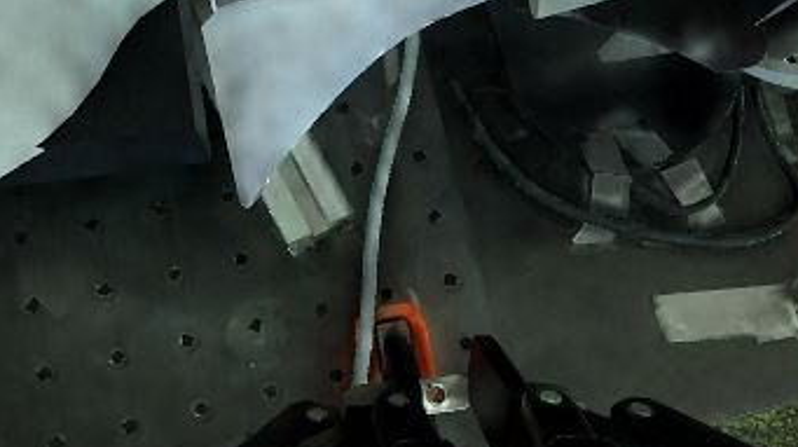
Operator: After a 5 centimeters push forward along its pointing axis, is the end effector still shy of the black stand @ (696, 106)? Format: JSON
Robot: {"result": true}
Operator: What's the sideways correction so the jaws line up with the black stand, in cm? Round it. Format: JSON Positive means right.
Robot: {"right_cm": 13}
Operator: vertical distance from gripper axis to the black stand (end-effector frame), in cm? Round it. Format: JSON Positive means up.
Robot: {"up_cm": 7}
